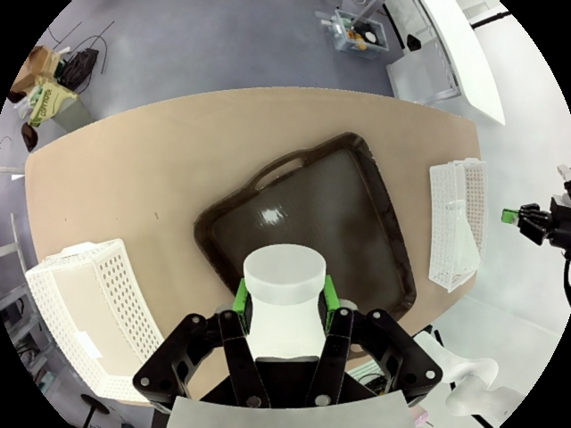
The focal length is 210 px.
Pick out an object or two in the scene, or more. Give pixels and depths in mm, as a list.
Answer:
- white plastic basket (453, 180): 314 mm

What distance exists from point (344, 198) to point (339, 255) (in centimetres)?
9.3

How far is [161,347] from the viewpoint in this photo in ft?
0.249

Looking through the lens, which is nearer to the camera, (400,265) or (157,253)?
(157,253)

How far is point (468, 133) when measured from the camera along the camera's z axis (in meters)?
0.430

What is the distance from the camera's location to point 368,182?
327 millimetres

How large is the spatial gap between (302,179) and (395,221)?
182 mm

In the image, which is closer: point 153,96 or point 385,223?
point 385,223

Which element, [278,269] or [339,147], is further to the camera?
[339,147]

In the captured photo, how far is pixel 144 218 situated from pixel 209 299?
0.154 m

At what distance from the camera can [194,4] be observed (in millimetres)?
884

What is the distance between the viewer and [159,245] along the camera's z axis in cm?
25.9

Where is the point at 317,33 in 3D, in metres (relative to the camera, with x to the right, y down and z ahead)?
(0.242, -1.382, 1.159)

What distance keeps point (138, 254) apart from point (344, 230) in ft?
1.060

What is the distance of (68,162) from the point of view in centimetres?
19.9

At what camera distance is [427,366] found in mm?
60

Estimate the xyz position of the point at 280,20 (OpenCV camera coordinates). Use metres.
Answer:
(-0.037, -1.448, 1.077)

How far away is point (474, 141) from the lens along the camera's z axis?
44.2cm
